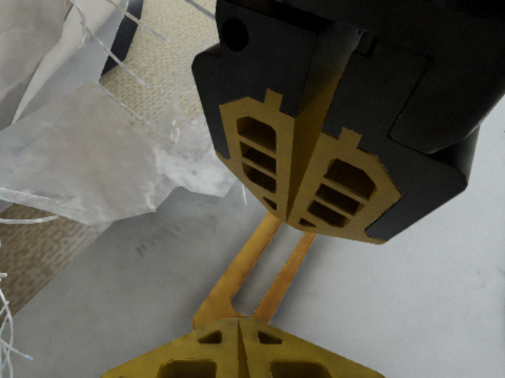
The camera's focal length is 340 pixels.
How much does the wrist need to advance for the fingertips to be even with the point at <479, 363>?

2.1cm.

How much does the wrist need to advance for the fingertips to be even with the point at <52, 152>?

4.2cm.

How much does the wrist need to advance for the fingertips to be even with the point at <444, 357>?

2.3cm.

How far should the fingers shift up or down, in the wrist frame, to be in line with the point at <52, 152>?

3.7cm up.

